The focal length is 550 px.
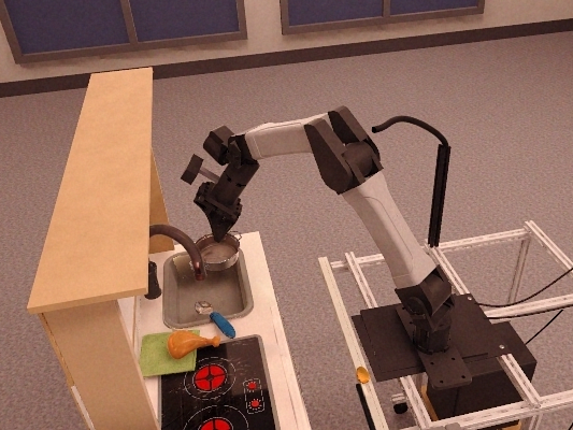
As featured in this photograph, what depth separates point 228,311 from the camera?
120.9 cm

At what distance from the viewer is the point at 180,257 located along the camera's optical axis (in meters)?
1.276

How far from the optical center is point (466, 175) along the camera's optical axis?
2675mm

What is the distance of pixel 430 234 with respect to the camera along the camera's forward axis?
1237 mm

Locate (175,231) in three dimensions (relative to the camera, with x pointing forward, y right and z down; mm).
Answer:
(1048, -209, 32)

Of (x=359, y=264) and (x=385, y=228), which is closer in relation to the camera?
(x=385, y=228)

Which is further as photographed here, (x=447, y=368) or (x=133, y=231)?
(x=447, y=368)

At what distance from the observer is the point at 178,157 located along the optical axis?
2.999 metres

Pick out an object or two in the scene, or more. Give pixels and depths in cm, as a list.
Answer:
- blue handled spoon [200,306]: 114.0 cm
- drumstick [178,341]: 101.3 cm
- tap spout [185,241]: 104.9 cm
- green napkin [154,354]: 103.1 cm
- pan [225,257]: 120.4 cm

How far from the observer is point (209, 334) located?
1.075 metres

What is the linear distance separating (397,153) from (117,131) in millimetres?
2229

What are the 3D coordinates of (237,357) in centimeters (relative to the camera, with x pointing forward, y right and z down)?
(101.9, -9.1, 26.4)

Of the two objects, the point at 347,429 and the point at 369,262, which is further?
the point at 347,429

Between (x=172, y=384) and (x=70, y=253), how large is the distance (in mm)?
455

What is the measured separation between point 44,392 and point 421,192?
1754 millimetres

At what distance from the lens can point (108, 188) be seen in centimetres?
71.1

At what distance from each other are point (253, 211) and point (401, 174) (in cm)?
77.3

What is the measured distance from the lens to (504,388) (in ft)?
4.440
